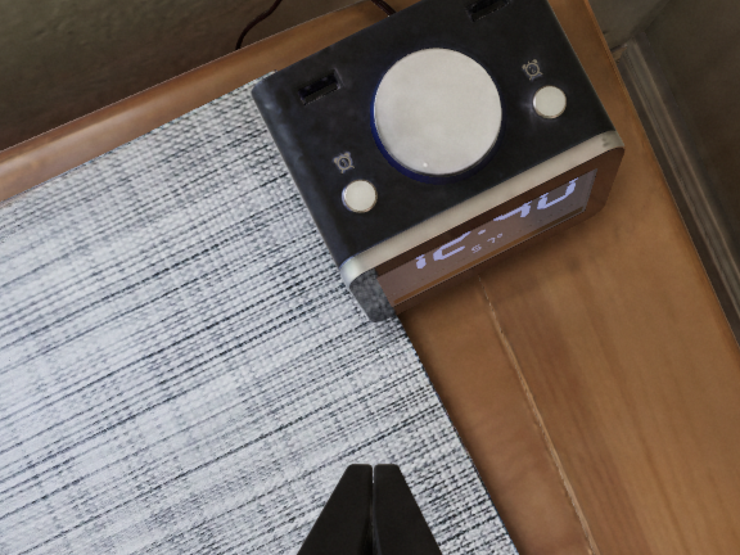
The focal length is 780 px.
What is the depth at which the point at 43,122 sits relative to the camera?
0.49 m

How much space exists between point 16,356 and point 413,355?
15.3cm

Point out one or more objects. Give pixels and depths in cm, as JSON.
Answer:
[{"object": "alarm clock power cord", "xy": [256, 21], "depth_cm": 35.2}, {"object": "black alarm clock", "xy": [382, 130], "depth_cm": 23.7}]

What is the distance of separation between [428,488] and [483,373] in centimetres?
4.9

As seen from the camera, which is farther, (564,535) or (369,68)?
(564,535)

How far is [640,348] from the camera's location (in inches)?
11.60

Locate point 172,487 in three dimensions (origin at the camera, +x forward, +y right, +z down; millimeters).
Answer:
(300, -75, 80)

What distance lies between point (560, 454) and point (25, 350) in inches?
8.25

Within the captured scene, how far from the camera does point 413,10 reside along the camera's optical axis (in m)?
0.24

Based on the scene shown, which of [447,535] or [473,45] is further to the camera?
[447,535]

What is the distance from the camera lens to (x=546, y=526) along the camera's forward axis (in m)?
0.29

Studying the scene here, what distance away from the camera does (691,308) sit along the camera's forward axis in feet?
0.97

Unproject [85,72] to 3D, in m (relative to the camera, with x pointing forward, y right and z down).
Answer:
(0.446, -0.161, -0.116)

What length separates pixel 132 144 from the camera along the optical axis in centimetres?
30.5

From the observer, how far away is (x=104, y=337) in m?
0.30

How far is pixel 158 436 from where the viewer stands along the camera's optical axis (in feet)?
0.99

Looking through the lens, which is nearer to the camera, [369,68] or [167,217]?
[369,68]

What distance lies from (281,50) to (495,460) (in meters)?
0.18
